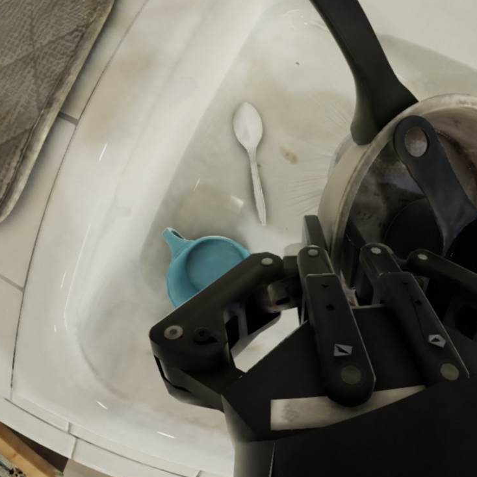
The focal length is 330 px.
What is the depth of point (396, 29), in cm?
30.1
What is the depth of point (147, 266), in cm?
36.1
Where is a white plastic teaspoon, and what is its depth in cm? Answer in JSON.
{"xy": [245, 121], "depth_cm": 35.4}
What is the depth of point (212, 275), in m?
0.384
